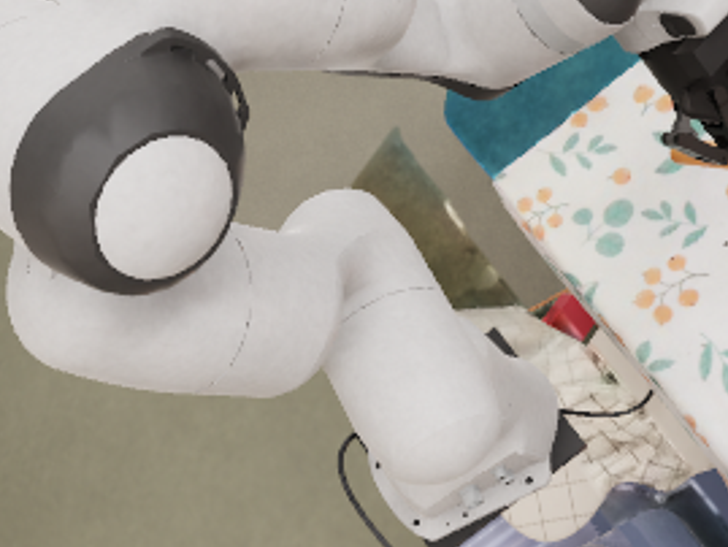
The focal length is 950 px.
Prompt: In this picture, how far from the camera is the surface at (139, 361) in centimetres?
Response: The depth is 52.8 cm.

Prompt: How much distance separates the camera from the surface at (36, 182) in centimetres?
Response: 40.5 cm.

Prompt: Nearer to camera: the surface at (718, 39), or the surface at (39, 112)?
Response: The surface at (39, 112), I think.

Prompt: How far do you reckon the surface at (401, 364) is from the surface at (358, 6) in centimetres?
Response: It's about 25.9 cm.

Prompt: Let me check the distance from the surface at (718, 39) to the surface at (518, 418). (Unit: centimetres)
Response: About 39.2 cm apart.

Prompt: Please report the distance between the lens and the surface at (358, 6). (Unit: centimetres)
Response: Depth: 51.1 cm.

Prompt: Could you estimate how far the surface at (518, 418) is from the camera in centimetres?
Response: About 91.5 cm from the camera.

Prompt: Camera-to-surface at (401, 364) range in centimetres?
Response: Maybe 67.1 cm.

